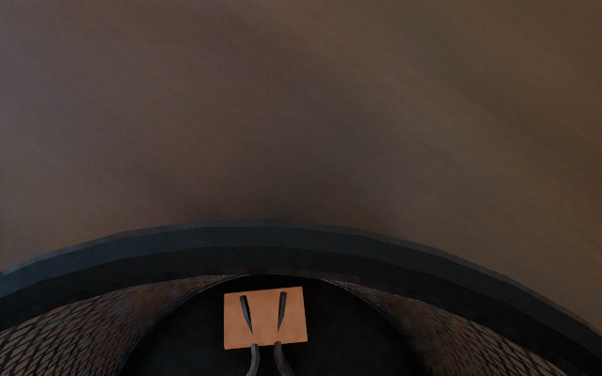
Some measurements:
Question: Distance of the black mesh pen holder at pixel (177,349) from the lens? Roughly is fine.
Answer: 0.13 metres

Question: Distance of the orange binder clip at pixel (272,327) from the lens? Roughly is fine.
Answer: 0.12 metres

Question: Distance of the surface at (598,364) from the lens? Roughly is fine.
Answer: 0.04 metres

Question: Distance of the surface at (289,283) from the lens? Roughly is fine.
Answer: 0.13 metres

